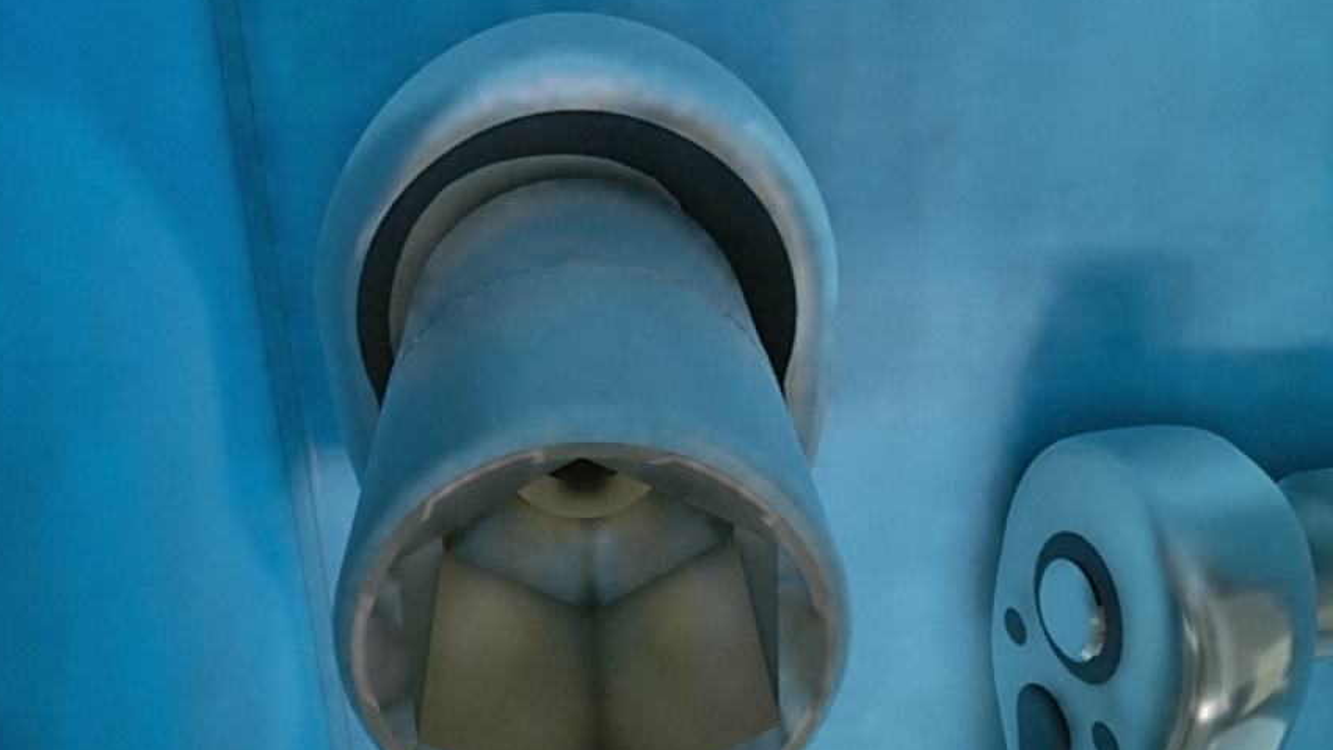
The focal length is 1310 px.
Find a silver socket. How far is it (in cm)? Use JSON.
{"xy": [623, 634], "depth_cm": 5.2}
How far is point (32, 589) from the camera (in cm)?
6.4
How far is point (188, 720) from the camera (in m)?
0.09
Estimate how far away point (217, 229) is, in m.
0.10
